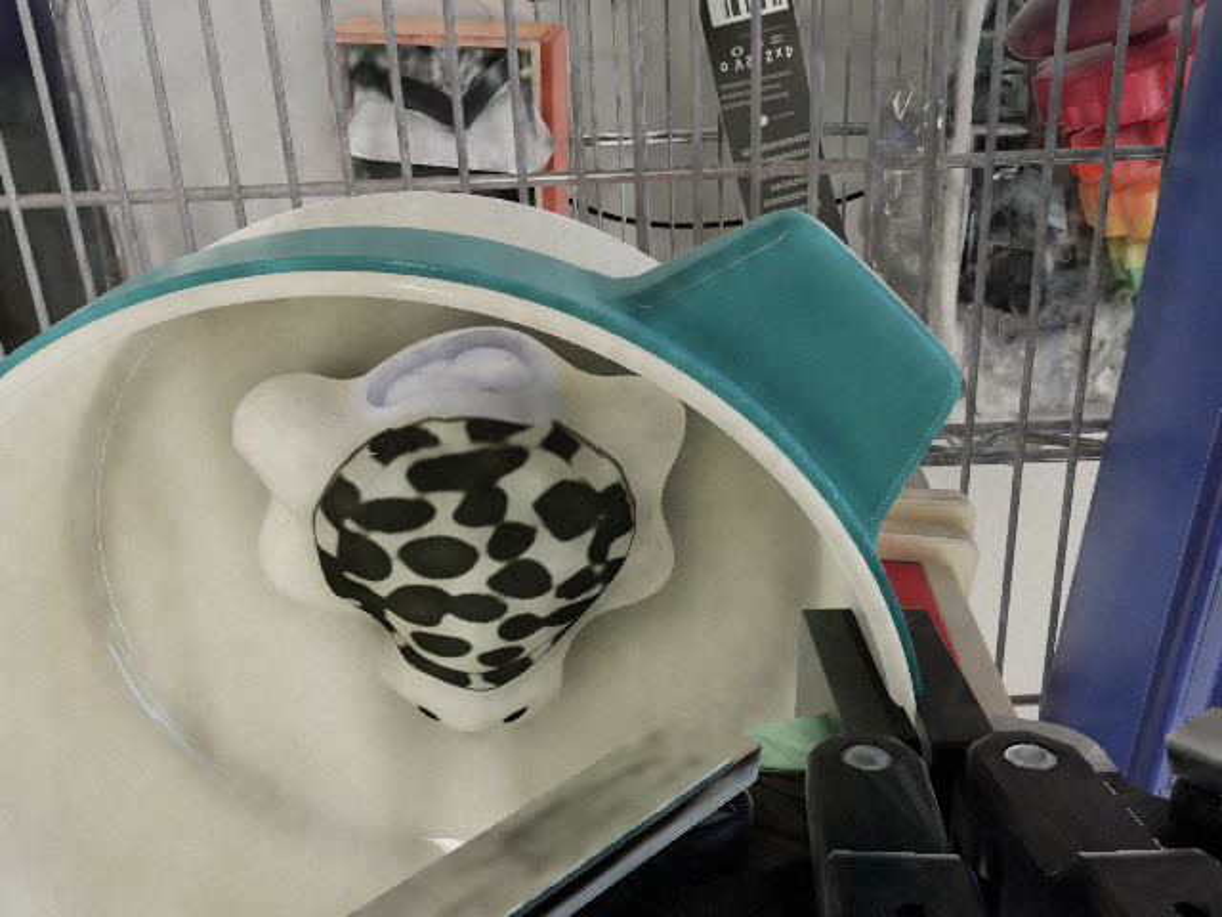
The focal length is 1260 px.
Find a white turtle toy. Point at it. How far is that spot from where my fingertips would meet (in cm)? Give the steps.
Where the fingertips would meet: at (858, 677), depth ≈ 17.0 cm
White turtle toy: at (484, 597), depth ≈ 17.3 cm
Forward = object depth − fingertip depth = 17.3 − 17.0 = 0.3 cm
Right of the fingertips ≈ -5.1 cm
Down from the fingertips ≈ -1.1 cm
Total distance = √(forward² + right² + down²) = √(0.3² + (-5.1)² + (-1.1)²) = 5.2 cm
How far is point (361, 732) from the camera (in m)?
0.213
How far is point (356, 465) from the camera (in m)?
0.166
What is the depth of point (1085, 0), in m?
0.749
